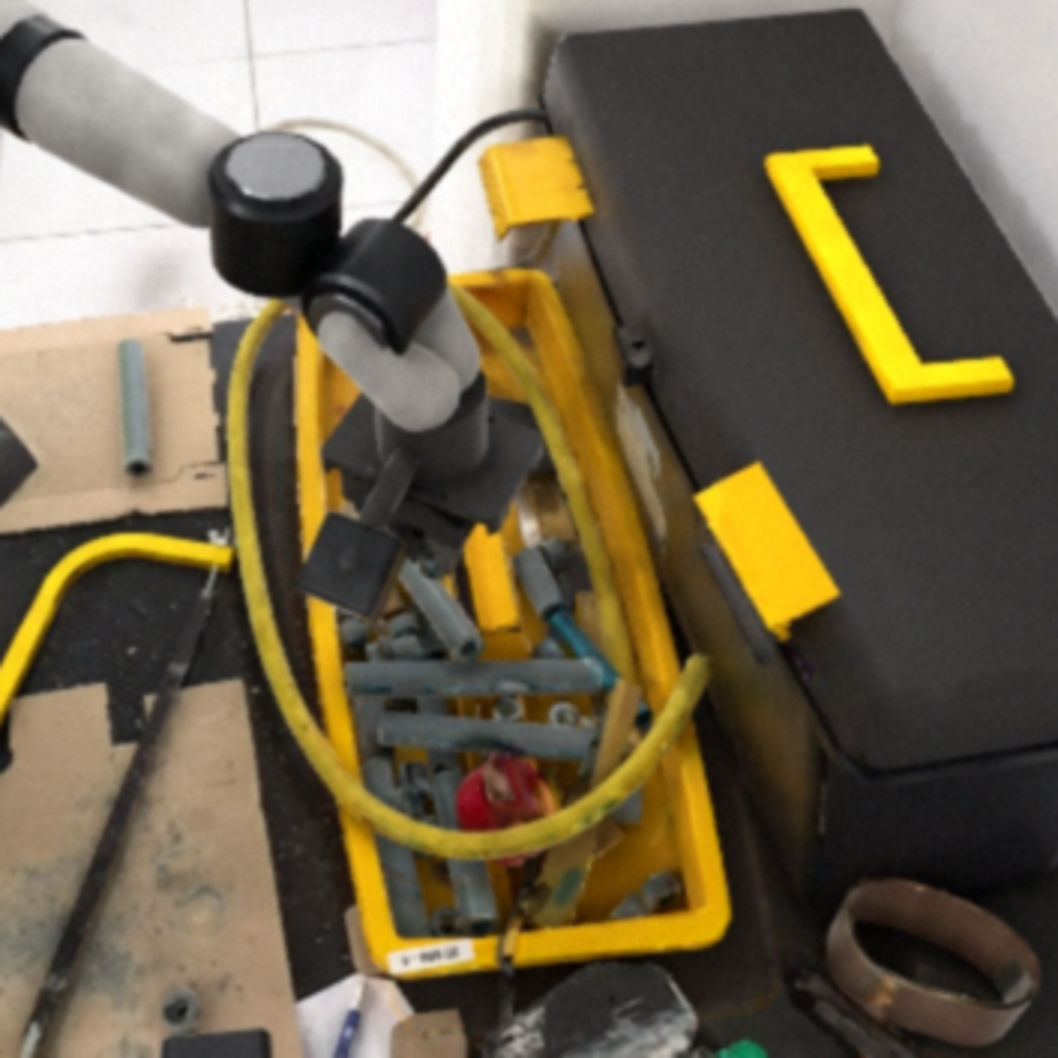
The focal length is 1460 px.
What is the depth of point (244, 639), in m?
0.926
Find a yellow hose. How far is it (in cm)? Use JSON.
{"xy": [439, 837], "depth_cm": 76.5}
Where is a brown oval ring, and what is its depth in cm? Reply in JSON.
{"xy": [906, 903], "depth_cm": 75.9}
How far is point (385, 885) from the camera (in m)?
0.796
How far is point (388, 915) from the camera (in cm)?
75.4
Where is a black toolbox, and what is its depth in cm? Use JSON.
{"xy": [942, 546], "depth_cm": 66.0}
